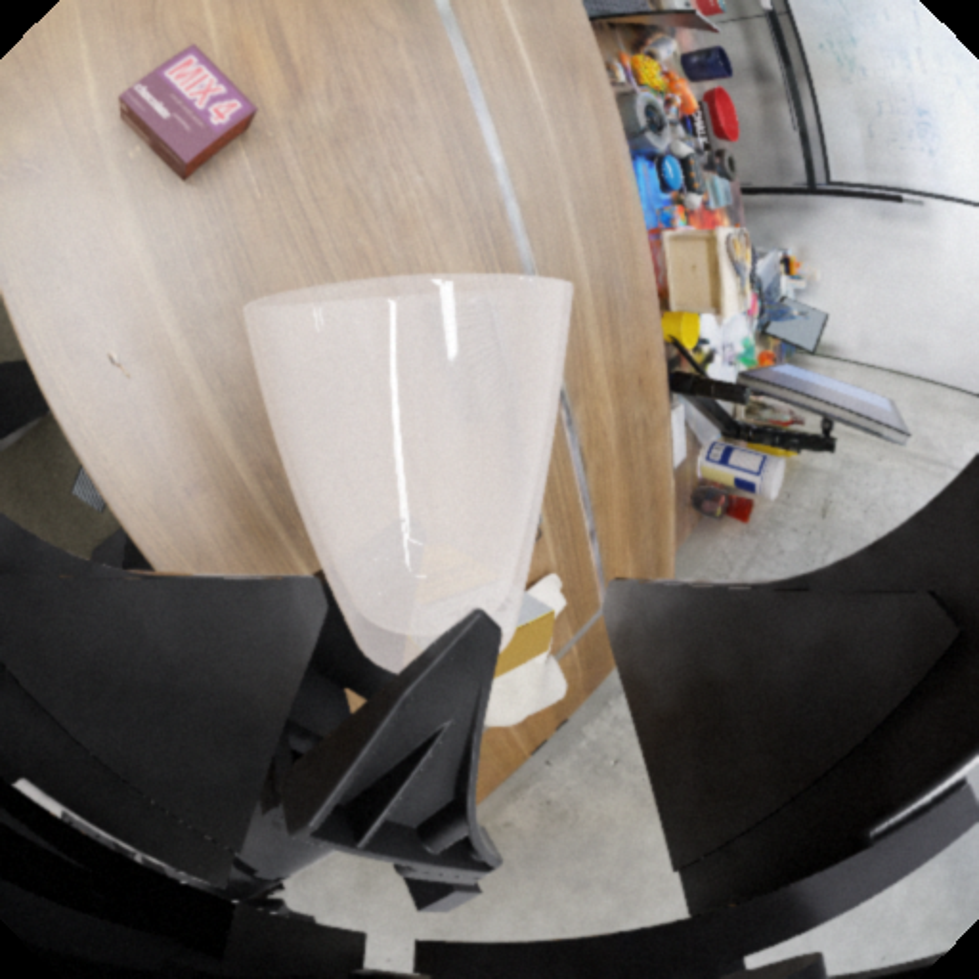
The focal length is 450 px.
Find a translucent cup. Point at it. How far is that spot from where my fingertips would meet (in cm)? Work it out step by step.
Where the fingertips would meet: pixel (462, 595), depth: about 11.1 cm
Translucent cup: pixel (459, 392), depth: about 8.1 cm
Forward = object depth - fingertip depth = 8.1 - 11.1 = -3.0 cm
Right of the fingertips: about 0.1 cm
Down from the fingertips: about -4.5 cm
Total distance = sqrt(forward^2 + right^2 + down^2) = sqrt((-3.0)^2 + 0.1^2 + (-4.5)^2) = 5.4 cm
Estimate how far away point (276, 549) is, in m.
0.363
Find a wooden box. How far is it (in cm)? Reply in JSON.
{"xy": [695, 264], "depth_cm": 62.3}
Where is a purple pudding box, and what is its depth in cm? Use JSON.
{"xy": [180, 129], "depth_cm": 17.9}
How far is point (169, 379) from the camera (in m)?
0.267
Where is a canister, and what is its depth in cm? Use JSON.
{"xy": [767, 478], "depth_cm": 93.8}
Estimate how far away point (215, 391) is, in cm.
29.4
